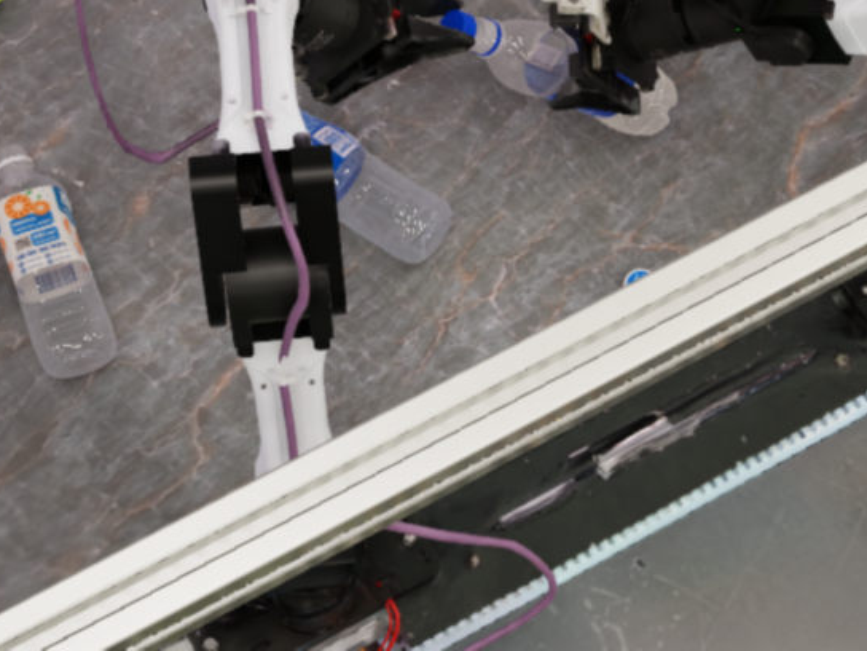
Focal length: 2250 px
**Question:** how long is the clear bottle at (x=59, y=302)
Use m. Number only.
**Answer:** 0.21

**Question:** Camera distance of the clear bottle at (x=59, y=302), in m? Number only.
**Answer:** 1.81

